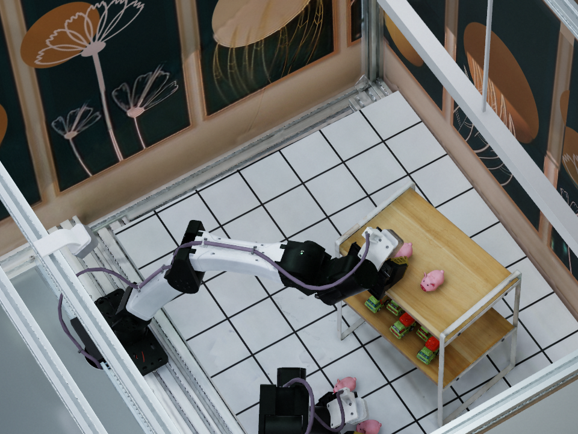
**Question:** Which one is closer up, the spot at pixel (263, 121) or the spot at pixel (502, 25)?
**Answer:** The spot at pixel (502, 25).

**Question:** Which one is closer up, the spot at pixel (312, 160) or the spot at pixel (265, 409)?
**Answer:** The spot at pixel (265, 409).

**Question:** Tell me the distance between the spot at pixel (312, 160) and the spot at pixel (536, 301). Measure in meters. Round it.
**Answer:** About 0.6 m.

